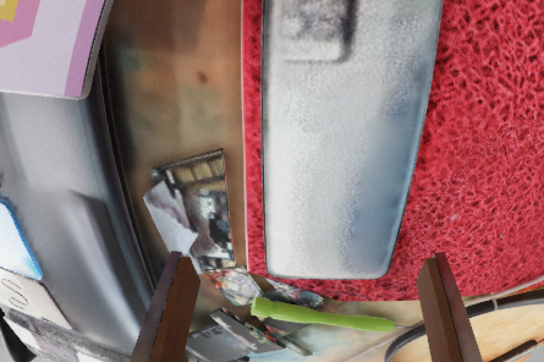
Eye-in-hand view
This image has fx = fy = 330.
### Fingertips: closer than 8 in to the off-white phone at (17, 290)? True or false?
False

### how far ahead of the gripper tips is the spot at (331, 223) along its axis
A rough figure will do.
2 in.

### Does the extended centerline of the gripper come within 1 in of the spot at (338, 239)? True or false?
False

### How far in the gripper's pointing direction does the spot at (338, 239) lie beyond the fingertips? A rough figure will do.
2 in in the pointing direction.

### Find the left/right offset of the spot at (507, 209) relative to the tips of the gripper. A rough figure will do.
Should be 5 in to the right.

